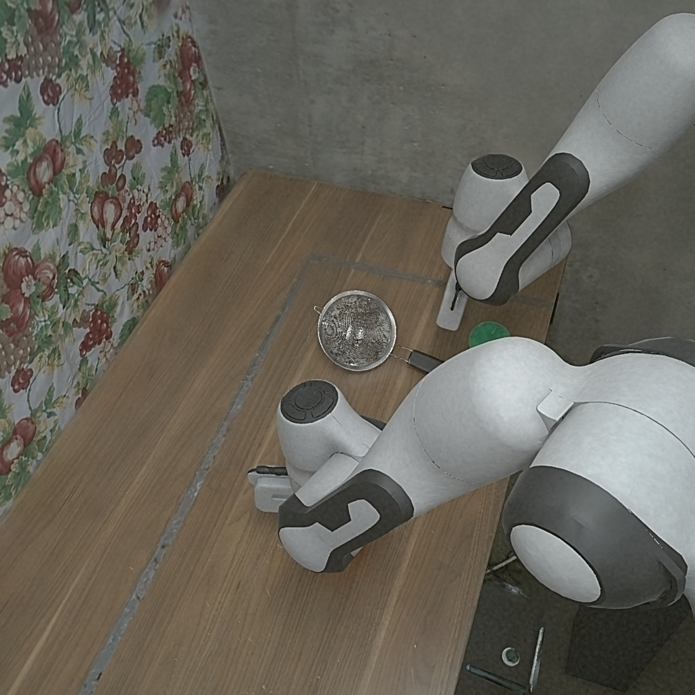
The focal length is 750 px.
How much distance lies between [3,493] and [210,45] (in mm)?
942

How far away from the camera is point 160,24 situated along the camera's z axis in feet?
4.41

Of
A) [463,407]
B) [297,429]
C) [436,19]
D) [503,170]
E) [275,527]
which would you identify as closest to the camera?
[463,407]

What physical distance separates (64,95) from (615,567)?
40.35 inches

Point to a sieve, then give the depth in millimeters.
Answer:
(425, 363), 1312 millimeters

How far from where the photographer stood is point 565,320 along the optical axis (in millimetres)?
1731

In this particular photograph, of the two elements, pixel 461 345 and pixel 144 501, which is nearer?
pixel 144 501

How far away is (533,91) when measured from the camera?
135.0 centimetres

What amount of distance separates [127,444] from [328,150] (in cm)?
75.4

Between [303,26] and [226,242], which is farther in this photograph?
[226,242]

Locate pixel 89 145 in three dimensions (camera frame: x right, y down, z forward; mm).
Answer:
(-414, -324, 1212)

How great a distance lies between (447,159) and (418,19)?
11.31 inches

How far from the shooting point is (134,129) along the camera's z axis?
132.6 centimetres

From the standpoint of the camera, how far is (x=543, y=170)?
86.7 centimetres

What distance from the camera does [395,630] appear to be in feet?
3.43

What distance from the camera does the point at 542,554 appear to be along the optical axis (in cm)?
48.0

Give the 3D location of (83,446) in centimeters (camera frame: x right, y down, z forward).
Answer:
(-44.3, 16.7, 126.7)

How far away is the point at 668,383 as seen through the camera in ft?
1.70
